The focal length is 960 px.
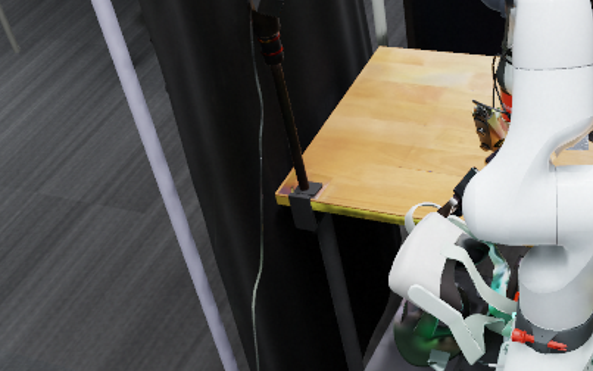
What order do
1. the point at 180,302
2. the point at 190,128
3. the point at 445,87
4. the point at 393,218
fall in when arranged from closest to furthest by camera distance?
1. the point at 190,128
2. the point at 393,218
3. the point at 445,87
4. the point at 180,302

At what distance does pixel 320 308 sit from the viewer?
2.41m

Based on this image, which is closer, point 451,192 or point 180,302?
point 451,192

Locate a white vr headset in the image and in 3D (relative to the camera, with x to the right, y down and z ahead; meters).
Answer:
(428, 290), at (0.209, 0.166, 1.499)

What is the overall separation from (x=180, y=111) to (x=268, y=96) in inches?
16.05

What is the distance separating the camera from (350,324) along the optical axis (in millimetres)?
2316

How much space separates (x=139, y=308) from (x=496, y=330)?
175.2 cm

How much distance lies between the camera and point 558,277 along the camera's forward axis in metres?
1.33

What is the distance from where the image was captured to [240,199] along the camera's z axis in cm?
194.2

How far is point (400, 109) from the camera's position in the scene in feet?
7.19

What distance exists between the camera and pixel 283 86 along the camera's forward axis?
1852 millimetres

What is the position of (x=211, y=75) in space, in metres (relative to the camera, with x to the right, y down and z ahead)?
(-0.157, -0.201, 1.783)

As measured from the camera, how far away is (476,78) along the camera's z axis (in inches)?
87.95

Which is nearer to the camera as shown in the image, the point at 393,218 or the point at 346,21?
the point at 393,218

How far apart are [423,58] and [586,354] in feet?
3.62

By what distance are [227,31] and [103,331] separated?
4.990 ft

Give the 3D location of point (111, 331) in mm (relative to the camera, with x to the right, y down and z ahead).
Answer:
(-585, 463, 3046)

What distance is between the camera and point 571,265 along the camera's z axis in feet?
4.28
